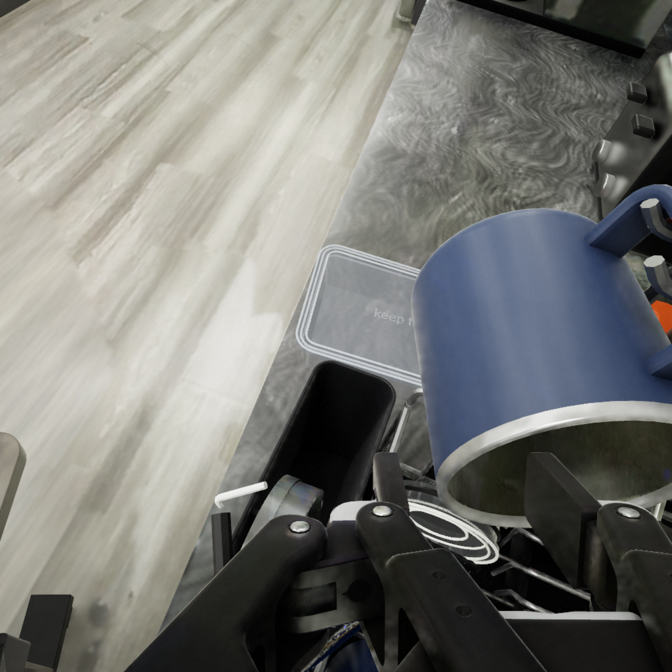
[request] Guess how far the spot at 440,449 is from the lens. (Unit: cm)
[reply] approx. 17.6 cm
[request] The spot at 90,239 — depth? (Unit: cm)
[reply] approx. 161.0 cm
[request] From the camera's point of view, is the spot at 550,178 more than 180 cm away? Yes or no?
[reply] no
[request] Relative to the camera, is the spot at 262,377 nearer than the spot at 584,428? Yes or no?
[reply] no
[request] How far away does the spot at 598,37 sit from the point where this was shot? (Unit: cm)
[reply] approx. 114.8 cm
[request] What's the camera's distance to the spot at 96,508? (Unit: cm)
[reply] approx. 116.2 cm
[request] If you stretched a string from the spot at 598,37 straight to the spot at 584,428, how long would it be? (Unit: cm)
[reply] approx. 125.1 cm
